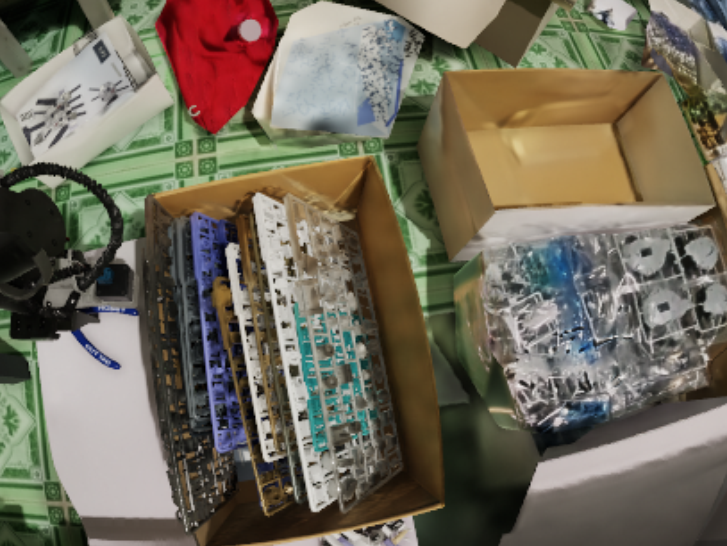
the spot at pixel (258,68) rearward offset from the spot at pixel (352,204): 14.5 inches
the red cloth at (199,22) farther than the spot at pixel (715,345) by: 8.4 inches
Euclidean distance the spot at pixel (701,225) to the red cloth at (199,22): 41.6 inches
